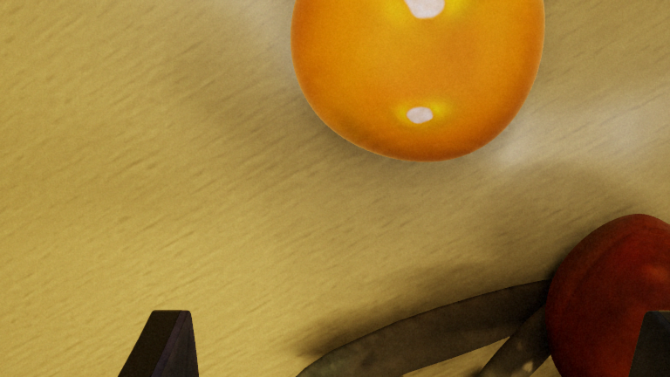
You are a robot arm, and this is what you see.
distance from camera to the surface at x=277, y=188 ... 22.6 cm
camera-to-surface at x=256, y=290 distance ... 24.3 cm
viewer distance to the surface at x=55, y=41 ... 20.3 cm
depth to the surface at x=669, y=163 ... 22.4 cm
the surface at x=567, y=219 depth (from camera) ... 23.3 cm
